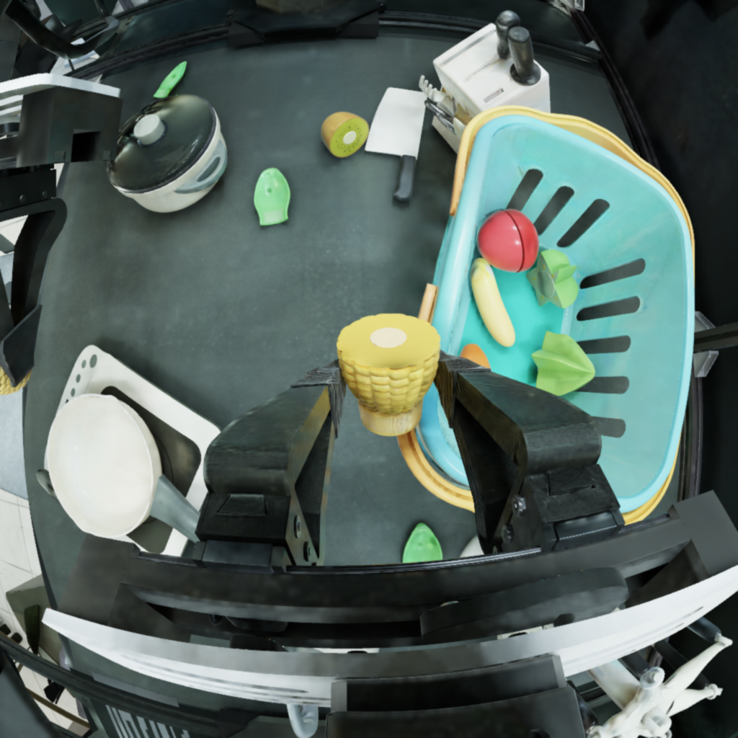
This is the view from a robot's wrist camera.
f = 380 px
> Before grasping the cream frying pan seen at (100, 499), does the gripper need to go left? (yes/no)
yes
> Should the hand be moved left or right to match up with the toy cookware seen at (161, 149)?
left
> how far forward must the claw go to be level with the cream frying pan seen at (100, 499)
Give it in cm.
2.3 centimeters
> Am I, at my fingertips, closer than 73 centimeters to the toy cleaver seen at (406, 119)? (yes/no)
yes
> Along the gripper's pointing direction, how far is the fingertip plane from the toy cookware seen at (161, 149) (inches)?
7.7 inches
